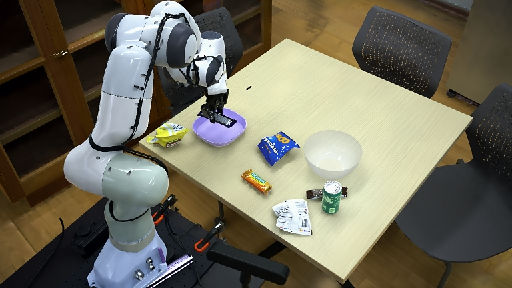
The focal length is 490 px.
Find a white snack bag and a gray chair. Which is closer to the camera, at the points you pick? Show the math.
White snack bag: at (298, 215), depth ≈ 153.9 cm
Gray chair: at (429, 93), depth ≈ 221.3 cm
Compare the depths: 153.9 < 221.3
Answer: white snack bag
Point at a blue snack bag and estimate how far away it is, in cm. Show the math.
Position in the image: (280, 146)
Edges: (263, 154), (289, 137)
Apparent span = √((289 − 263)² + (154 − 137)²) = 31 px
Actual span ≈ 11.6 cm
Distance from the camera = focal length × actual span / apparent span = 490 × 11.6 / 31 = 183.4 cm
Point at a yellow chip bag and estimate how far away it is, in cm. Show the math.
Position in the image: (167, 133)
Edges: (164, 146), (172, 123)
Apparent span = √((172 − 164)² + (146 − 123)²) = 24 px
Actual span ≈ 8.9 cm
Distance from the camera = focal length × actual span / apparent span = 490 × 8.9 / 24 = 181.7 cm
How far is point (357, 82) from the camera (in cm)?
208.5
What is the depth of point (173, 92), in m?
2.280
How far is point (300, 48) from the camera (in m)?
2.278
